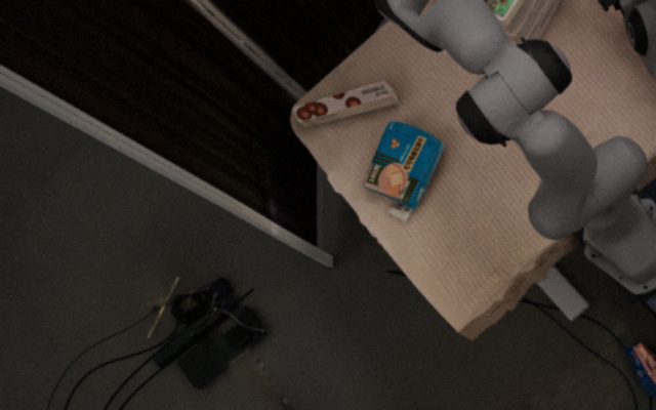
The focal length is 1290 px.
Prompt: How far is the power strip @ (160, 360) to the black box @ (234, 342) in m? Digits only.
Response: 0.26

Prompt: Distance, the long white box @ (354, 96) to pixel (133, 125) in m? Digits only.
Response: 0.55

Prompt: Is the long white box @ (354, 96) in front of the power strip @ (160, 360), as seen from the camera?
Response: Yes

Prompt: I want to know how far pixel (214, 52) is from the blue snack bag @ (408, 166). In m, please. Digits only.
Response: 0.61

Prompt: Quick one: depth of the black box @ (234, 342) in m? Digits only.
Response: 3.91

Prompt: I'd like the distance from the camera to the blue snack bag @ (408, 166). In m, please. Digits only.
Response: 3.02

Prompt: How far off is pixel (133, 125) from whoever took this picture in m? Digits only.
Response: 2.90

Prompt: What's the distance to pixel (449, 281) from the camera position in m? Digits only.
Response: 2.96

